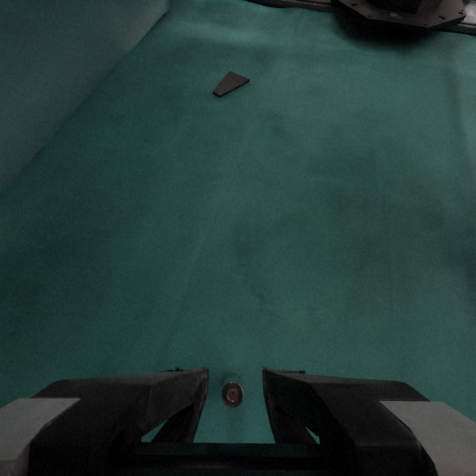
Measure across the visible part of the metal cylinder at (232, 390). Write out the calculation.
Actual size ≈ 1.1 cm
Edges: (222, 390), (243, 390)
Apparent size = 243 − 222 = 21 px
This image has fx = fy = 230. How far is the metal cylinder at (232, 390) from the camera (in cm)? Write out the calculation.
Depth = focal length × actual size / apparent size = 230 × 1.1 / 21 = 12.0 cm
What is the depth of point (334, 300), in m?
0.20
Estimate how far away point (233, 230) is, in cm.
22.4
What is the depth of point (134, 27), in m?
0.35
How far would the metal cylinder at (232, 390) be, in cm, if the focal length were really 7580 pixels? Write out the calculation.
Depth = focal length × actual size / apparent size = 7580 × 1.1 / 21 = 397.0 cm
